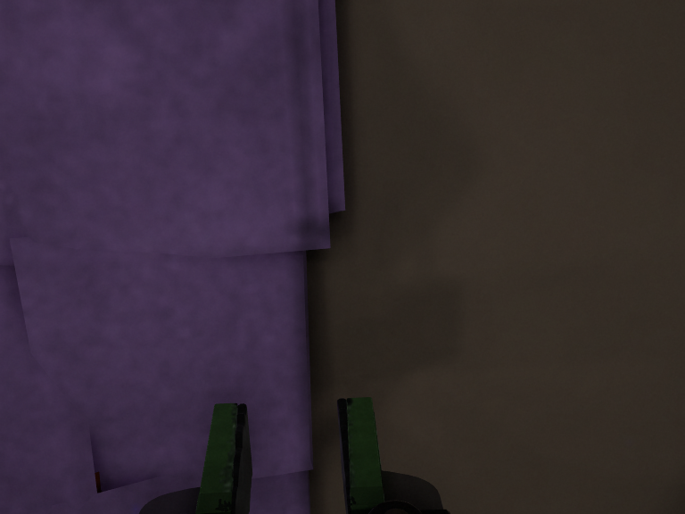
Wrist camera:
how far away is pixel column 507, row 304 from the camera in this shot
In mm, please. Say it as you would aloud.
One hundred ninety-two millimetres.

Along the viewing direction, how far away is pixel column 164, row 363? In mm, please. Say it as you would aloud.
One hundred seventy-one millimetres.

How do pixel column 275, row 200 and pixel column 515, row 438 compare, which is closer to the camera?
Pixel column 275, row 200.

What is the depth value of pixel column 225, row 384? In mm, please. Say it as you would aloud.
One hundred seventy-seven millimetres.

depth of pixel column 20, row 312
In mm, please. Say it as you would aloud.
One hundred sixty-two millimetres.

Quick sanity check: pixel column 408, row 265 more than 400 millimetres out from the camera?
No.

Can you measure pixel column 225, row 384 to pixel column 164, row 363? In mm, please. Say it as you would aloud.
Eighteen millimetres.

